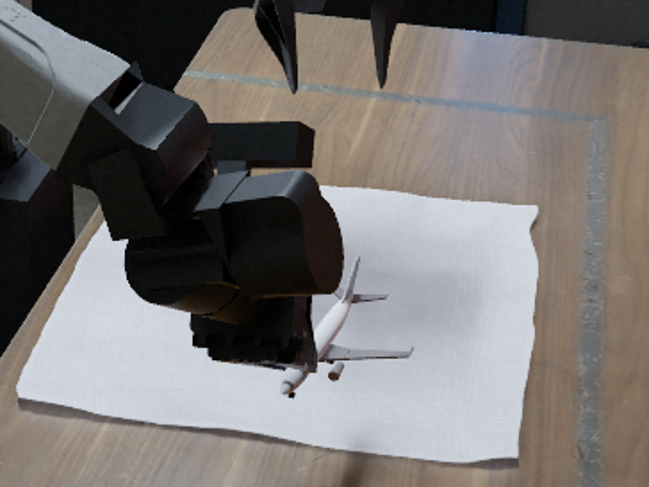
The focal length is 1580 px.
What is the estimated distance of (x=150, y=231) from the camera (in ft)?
2.94

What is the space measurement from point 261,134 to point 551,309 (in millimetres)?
467

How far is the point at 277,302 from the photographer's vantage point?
1.01 meters

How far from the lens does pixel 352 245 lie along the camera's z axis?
1.46 metres

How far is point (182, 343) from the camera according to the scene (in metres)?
1.30

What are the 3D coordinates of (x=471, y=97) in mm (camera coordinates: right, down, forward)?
(162, -162, 1761)

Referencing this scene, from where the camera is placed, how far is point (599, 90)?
1791 millimetres

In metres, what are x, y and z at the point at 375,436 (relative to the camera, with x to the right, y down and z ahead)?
(0.038, 0.146, 1.204)

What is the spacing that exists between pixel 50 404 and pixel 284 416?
7.18 inches

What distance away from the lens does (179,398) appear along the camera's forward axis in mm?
1224

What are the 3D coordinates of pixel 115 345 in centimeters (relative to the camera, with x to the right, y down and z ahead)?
(-17.1, 8.3, 128.9)

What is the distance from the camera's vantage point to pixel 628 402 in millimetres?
1264

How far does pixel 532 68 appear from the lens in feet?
6.03

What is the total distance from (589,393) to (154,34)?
2.14 metres

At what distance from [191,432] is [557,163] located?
58.8 centimetres

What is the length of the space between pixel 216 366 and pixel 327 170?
370mm

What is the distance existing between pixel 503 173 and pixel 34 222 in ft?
1.54

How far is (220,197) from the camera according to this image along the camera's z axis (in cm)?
90.6
